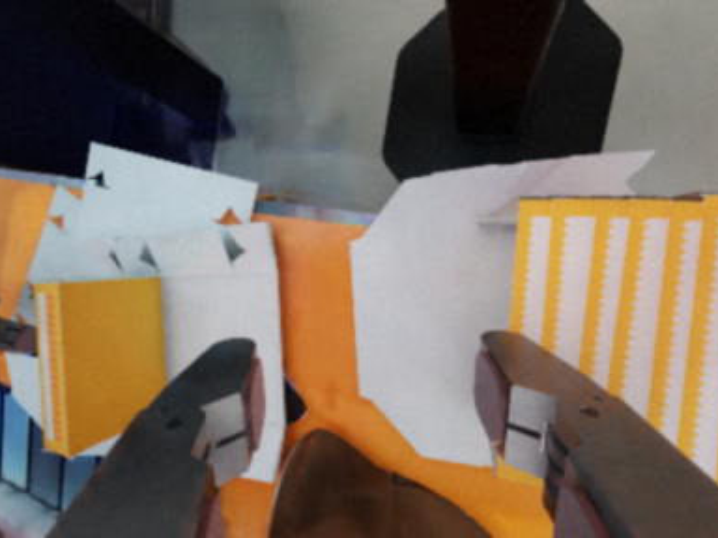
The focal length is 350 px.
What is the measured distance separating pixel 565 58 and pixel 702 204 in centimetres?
86.7

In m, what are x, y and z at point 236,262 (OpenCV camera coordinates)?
(-0.142, -0.008, 0.391)

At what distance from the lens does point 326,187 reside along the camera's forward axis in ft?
4.24

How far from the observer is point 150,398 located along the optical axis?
40.6 cm

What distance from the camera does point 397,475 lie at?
14.09 inches

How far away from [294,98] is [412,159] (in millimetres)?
634

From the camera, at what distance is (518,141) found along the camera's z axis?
87.2cm

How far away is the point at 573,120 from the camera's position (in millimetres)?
849

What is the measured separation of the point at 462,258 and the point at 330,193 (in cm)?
101.5

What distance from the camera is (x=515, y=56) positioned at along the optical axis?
54.4cm

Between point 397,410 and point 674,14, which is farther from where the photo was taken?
point 674,14

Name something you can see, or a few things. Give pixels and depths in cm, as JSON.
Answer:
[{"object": "striped box", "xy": [634, 318], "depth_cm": 19.6}]

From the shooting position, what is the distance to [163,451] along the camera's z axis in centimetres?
8.9

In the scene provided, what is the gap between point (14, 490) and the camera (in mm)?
545

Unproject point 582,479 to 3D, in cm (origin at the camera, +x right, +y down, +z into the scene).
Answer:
(5.2, 4.9, 8.4)

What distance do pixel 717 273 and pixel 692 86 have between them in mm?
1192

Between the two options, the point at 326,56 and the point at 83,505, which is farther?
the point at 326,56

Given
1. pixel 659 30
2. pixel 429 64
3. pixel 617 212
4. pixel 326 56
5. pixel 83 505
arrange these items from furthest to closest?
pixel 326 56, pixel 659 30, pixel 429 64, pixel 617 212, pixel 83 505
